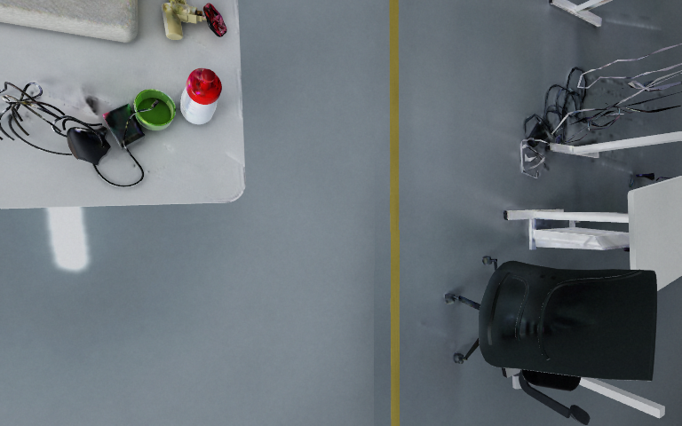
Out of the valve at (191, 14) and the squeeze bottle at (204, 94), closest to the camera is the squeeze bottle.
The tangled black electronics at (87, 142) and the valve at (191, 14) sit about 273 mm from each other.
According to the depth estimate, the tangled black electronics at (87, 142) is 539 mm from the camera.
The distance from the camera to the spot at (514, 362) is 1250 mm.
